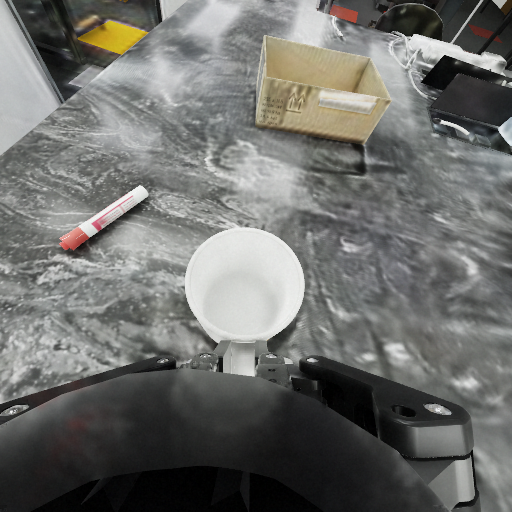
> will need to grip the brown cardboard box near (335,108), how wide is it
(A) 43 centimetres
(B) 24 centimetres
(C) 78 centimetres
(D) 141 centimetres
B
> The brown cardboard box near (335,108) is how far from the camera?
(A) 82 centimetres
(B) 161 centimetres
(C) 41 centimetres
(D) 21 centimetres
C
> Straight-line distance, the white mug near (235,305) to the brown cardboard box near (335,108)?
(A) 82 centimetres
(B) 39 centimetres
B
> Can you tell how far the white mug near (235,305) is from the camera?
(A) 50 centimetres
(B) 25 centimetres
B
